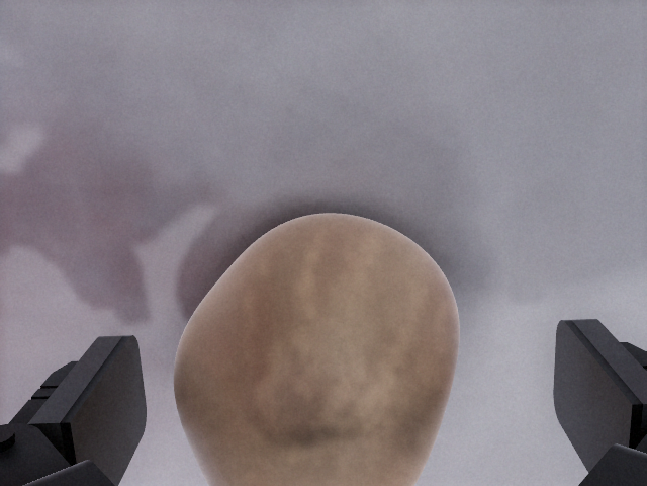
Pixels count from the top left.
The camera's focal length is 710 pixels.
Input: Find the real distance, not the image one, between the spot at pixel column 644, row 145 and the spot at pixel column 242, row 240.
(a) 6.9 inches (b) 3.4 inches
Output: b
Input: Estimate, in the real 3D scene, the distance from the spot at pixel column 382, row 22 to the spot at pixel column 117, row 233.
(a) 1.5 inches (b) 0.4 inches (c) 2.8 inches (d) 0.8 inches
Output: c
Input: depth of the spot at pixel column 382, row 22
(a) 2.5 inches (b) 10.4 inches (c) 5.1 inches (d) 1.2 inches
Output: c
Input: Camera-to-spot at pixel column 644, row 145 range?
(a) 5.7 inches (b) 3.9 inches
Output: a
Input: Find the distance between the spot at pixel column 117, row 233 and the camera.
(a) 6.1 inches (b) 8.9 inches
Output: a
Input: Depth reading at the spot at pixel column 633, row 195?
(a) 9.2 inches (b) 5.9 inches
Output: b
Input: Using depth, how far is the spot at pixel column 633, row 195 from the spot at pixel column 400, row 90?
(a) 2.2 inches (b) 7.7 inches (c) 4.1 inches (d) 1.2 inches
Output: a
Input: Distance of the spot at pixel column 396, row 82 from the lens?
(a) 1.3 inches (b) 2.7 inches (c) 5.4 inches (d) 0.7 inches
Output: c
